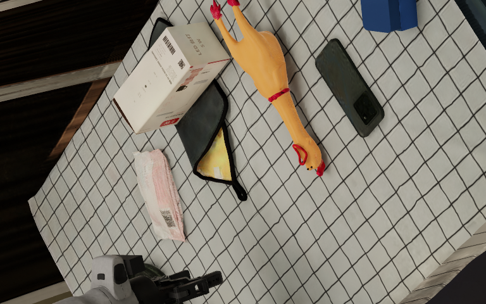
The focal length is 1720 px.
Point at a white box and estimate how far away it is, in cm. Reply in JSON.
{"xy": [174, 78], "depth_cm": 291.0}
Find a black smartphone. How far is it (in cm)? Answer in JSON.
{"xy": [348, 87], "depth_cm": 271.5}
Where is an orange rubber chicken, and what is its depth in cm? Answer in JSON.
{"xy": [260, 52], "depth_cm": 278.4}
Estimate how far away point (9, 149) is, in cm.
381.0
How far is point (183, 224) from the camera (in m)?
3.18
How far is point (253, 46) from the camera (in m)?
2.79
